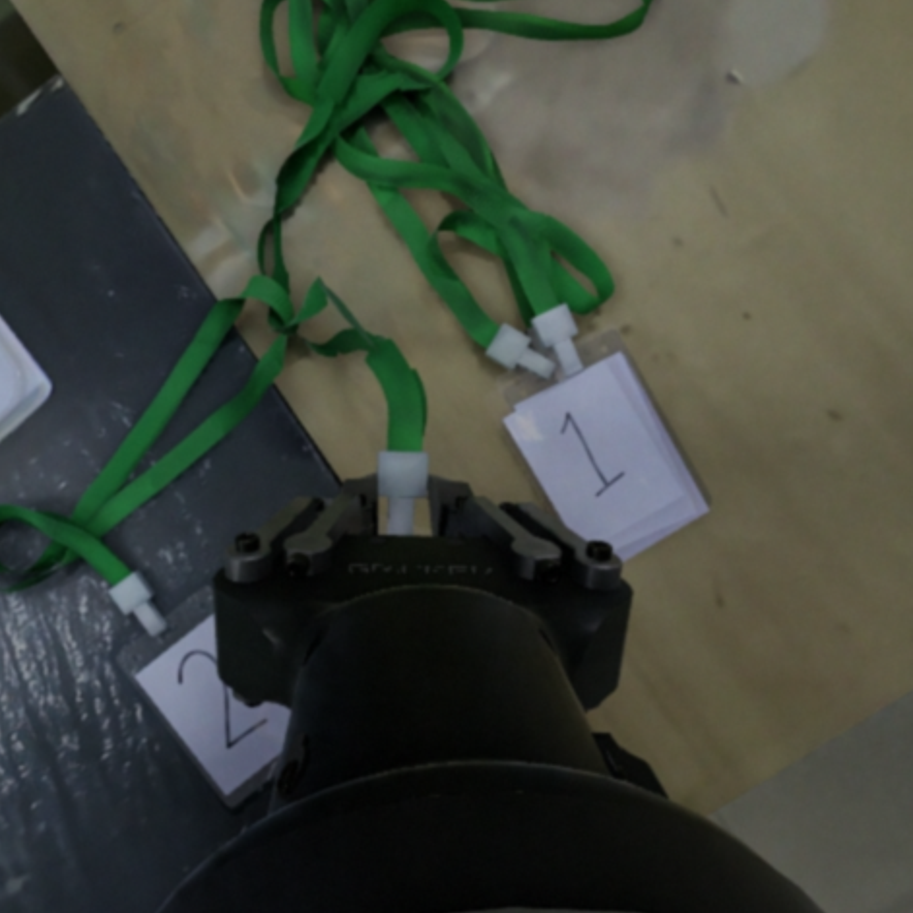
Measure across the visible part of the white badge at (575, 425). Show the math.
Physical span: about 14.0 cm
Edge pixels: (520, 331), (642, 538)
Apparent span = sqrt((642 - 520)^2 + (538 - 331)^2) = 240 px
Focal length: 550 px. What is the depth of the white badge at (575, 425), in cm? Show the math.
Distance from the camera = focal length * physical span / apparent span = 550 * 14.0 / 240 = 32.1 cm
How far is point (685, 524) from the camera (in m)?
0.321
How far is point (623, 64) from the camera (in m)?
0.323
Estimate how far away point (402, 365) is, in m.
0.232
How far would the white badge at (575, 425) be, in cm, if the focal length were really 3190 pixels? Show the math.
Distance from the camera = focal length * physical span / apparent span = 3190 * 14.0 / 240 = 186.1 cm
